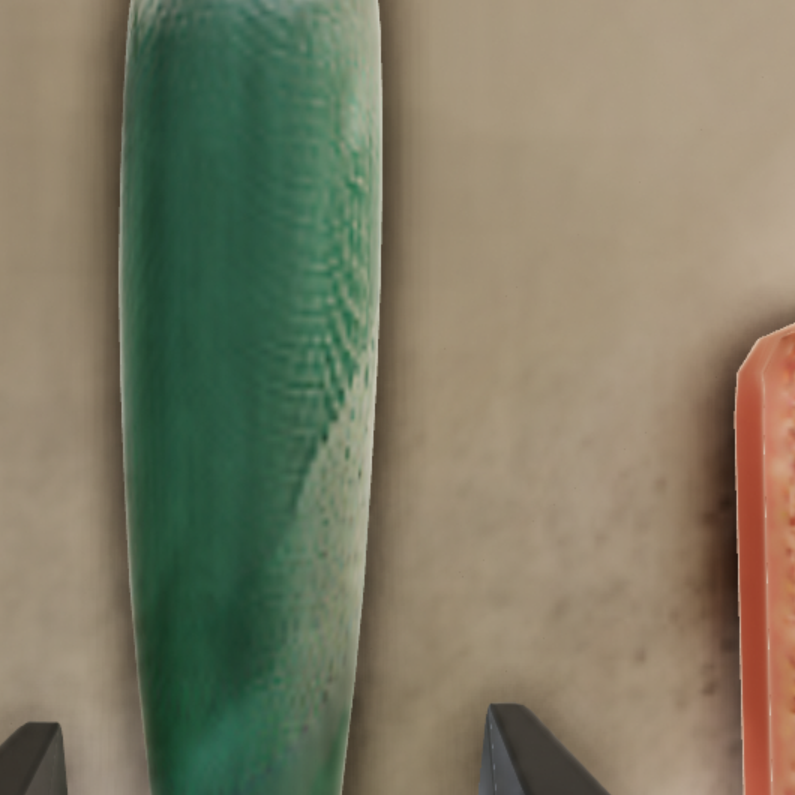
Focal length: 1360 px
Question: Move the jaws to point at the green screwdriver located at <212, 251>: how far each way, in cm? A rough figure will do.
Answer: left: 0 / up: 4

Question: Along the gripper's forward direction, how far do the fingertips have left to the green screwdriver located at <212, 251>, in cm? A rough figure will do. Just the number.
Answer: 1

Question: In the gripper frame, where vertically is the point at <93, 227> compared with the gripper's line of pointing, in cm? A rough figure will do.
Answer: up: 4

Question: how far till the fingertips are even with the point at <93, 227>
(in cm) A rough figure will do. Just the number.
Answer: 3

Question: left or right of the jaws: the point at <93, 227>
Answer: left

